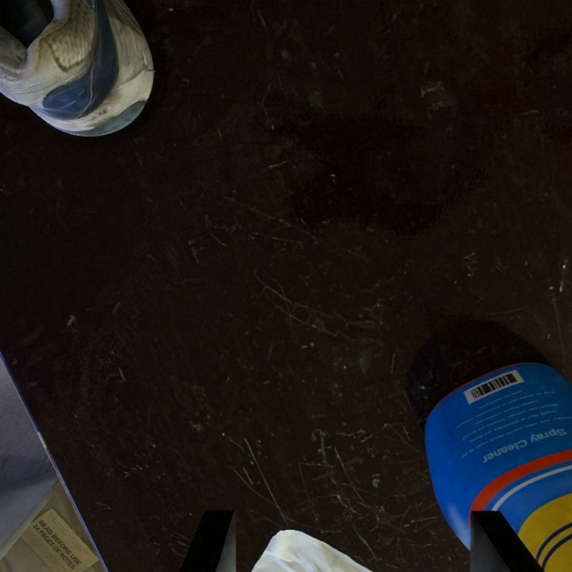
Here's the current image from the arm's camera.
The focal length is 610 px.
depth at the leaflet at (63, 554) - 52.6 inches
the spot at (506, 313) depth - 16.9 inches
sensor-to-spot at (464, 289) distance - 16.9 inches
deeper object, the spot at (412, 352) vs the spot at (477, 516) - the spot at (412, 352)
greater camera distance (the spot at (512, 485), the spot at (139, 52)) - the spot at (139, 52)
